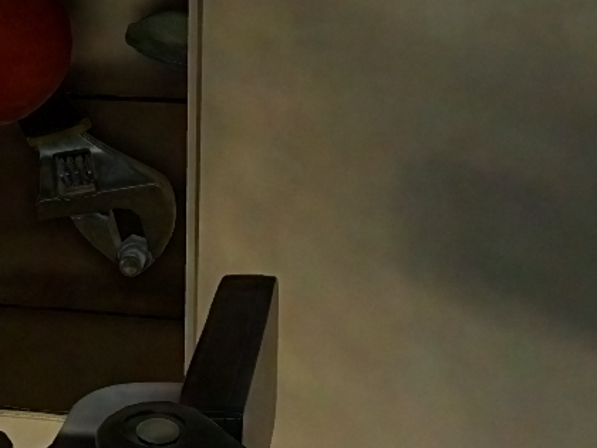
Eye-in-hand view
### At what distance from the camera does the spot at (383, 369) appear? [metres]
0.196 m.

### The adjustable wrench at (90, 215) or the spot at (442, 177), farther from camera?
The adjustable wrench at (90, 215).

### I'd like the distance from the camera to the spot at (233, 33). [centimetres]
21.0 cm.

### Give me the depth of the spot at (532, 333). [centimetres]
17.1 cm.

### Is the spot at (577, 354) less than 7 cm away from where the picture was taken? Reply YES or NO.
NO.

